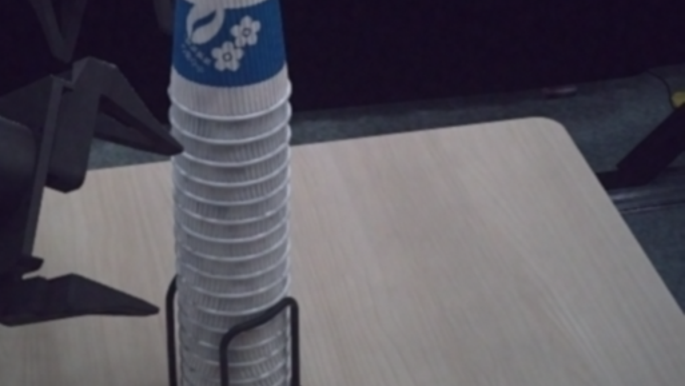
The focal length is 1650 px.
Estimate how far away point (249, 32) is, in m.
1.005
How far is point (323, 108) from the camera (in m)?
2.679
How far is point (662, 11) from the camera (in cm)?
271.5
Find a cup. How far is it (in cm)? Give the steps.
Position in the image: (246, 135)
Edge pixels: (172, 125), (288, 122)
Span in pixels = √((288 - 172)² + (125 - 122)²) = 116 px
Real span ≈ 7.4 cm
Distance = focal length × real span / span in pixels = 1650 × 7.4 / 116 = 105.3 cm
